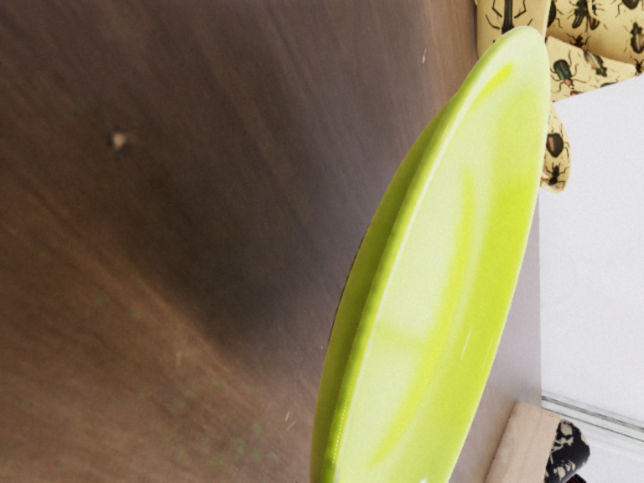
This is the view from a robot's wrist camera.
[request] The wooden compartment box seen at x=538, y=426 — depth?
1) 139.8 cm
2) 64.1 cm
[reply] 2
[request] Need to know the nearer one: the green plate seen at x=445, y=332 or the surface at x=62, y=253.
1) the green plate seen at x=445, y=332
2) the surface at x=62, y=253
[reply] 2
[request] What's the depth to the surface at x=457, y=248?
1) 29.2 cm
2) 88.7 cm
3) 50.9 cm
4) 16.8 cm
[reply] 4
